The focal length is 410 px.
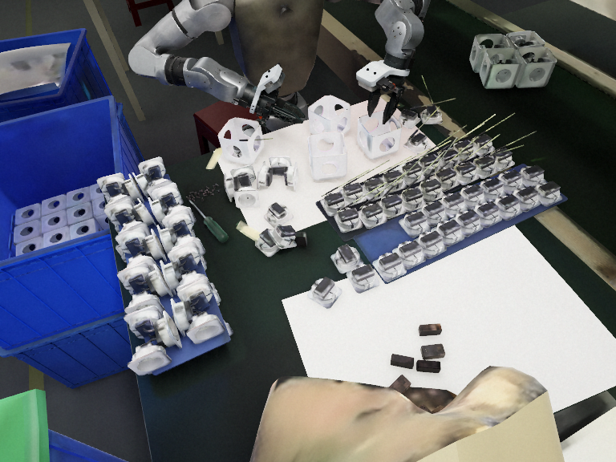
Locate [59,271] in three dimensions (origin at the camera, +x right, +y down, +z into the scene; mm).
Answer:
(-607, 99, 1001)

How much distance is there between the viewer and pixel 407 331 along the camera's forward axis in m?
0.692

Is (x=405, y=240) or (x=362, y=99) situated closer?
(x=405, y=240)

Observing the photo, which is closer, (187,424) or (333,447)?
(333,447)

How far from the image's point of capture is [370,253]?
2.602 ft

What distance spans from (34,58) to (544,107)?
5.667 feet

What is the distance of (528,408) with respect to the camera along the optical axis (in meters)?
0.374

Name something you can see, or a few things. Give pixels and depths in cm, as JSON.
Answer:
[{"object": "crate", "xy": [91, 340], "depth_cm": 125.7}, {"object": "white grey component", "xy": [491, 208], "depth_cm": 80.9}, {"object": "white housing", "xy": [340, 157], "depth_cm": 87.5}]

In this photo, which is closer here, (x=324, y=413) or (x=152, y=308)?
(x=324, y=413)

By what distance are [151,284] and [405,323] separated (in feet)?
1.419

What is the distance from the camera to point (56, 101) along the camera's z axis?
1355 mm

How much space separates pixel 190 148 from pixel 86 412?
135.6 cm

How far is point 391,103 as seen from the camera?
862mm

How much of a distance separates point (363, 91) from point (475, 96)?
0.353 meters

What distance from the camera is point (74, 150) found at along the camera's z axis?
1.395 metres

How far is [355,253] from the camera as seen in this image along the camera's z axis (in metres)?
0.780

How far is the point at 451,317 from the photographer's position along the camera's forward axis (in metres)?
0.703

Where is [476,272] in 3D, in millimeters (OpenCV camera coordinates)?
(310, 76, 755)
